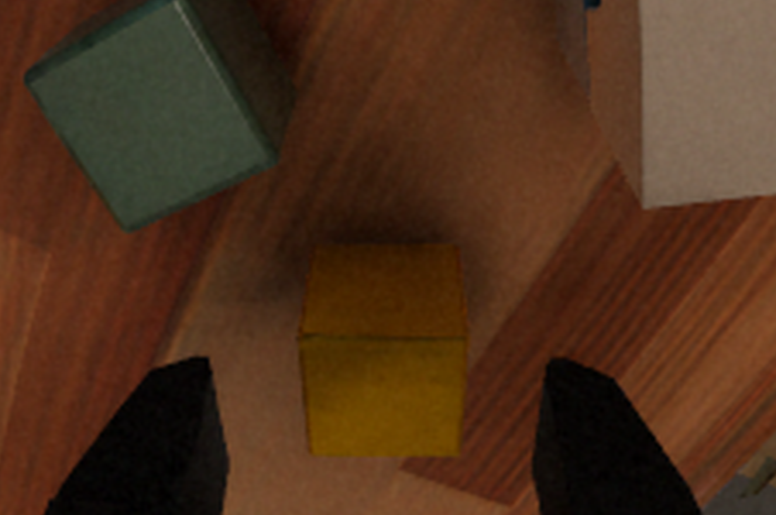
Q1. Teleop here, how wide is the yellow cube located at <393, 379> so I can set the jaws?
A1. 1.1 inches

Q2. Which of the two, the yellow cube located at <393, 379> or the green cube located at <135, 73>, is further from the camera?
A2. the yellow cube

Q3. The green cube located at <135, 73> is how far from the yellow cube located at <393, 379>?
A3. 2.5 inches

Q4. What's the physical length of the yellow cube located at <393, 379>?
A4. 1.5 inches

